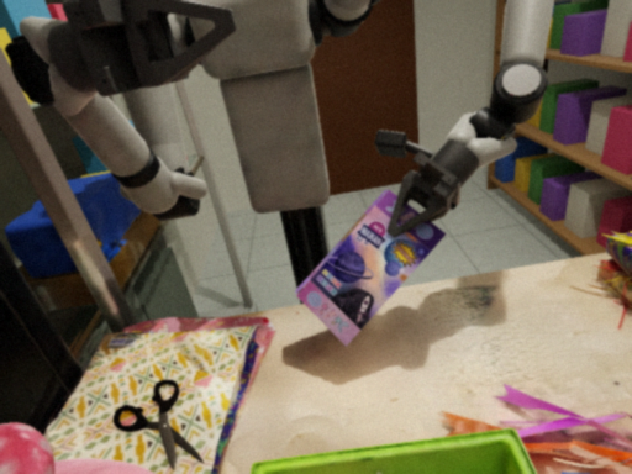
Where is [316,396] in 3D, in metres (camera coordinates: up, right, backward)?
(-0.216, 0.001, -0.543)

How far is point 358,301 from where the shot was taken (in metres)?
0.55

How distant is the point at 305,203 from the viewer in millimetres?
836

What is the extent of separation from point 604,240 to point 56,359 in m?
2.10

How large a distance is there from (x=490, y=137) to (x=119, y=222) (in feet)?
2.36

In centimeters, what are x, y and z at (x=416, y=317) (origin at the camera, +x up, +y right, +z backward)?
(-12.9, 16.1, -64.3)

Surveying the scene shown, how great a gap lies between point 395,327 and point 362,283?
0.13 meters

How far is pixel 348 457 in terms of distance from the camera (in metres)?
0.40

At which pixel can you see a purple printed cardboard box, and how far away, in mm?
(365, 267), 552 mm

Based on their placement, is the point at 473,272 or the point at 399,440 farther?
the point at 473,272

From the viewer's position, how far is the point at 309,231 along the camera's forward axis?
1018 millimetres

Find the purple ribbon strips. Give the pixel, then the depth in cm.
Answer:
(572, 422), 43.6 cm

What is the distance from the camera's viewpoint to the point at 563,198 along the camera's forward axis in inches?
80.08

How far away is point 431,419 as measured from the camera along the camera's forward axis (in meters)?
0.49

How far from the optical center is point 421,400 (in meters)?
0.51

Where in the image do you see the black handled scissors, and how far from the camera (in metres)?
(162, 426), 0.525 metres

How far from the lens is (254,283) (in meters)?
2.22

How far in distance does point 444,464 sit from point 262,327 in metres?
0.36

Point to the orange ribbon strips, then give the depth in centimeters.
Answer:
(615, 457), 39.7 centimeters

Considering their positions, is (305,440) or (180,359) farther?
(180,359)

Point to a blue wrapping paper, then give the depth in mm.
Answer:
[224, 444], 499 mm

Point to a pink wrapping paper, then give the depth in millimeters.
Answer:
(264, 328), 676 millimeters

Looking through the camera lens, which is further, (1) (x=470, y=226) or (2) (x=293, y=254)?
(1) (x=470, y=226)
